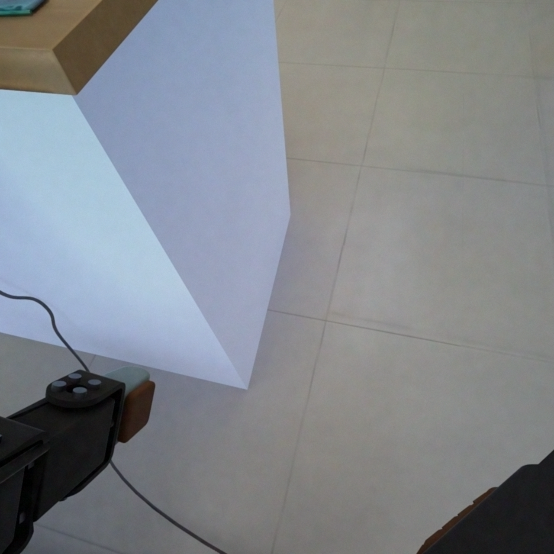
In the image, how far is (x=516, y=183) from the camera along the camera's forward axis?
48.69 inches

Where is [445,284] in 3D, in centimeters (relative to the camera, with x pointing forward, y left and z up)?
(106.4, -45.8, -2.1)

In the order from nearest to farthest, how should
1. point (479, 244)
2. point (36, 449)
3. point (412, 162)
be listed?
point (36, 449), point (479, 244), point (412, 162)

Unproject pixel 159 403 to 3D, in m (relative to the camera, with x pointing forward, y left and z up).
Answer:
(0.954, 0.286, -0.308)

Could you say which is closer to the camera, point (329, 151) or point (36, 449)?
point (36, 449)

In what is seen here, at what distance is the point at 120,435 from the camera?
0.454 ft

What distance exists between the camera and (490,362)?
3.085 feet

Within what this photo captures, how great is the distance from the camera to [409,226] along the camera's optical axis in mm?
1180

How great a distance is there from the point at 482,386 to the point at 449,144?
851 millimetres

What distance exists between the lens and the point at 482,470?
82.0 cm

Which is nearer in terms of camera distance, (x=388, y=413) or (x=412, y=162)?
(x=388, y=413)

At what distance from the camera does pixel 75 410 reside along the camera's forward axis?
0.383ft

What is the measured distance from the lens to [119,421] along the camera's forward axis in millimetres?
137

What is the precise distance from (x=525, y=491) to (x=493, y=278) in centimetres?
114.2

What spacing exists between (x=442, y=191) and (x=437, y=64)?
0.73m

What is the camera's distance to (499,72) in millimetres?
1556

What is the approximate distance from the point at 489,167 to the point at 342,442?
1003 mm

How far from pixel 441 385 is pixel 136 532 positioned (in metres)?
0.74

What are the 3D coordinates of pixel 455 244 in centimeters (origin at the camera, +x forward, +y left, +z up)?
(113.2, -51.6, 9.4)

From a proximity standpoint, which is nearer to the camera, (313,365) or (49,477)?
(49,477)

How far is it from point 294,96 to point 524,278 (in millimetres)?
1083

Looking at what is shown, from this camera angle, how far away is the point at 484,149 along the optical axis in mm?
1329

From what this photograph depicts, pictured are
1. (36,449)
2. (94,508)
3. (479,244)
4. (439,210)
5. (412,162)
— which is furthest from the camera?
(412,162)
